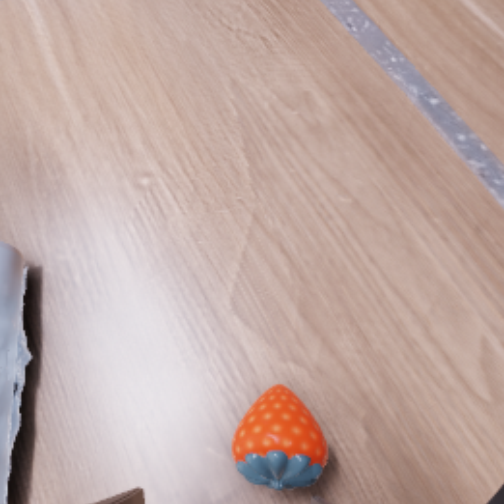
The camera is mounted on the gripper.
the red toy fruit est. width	46 mm
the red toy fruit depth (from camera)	171 mm
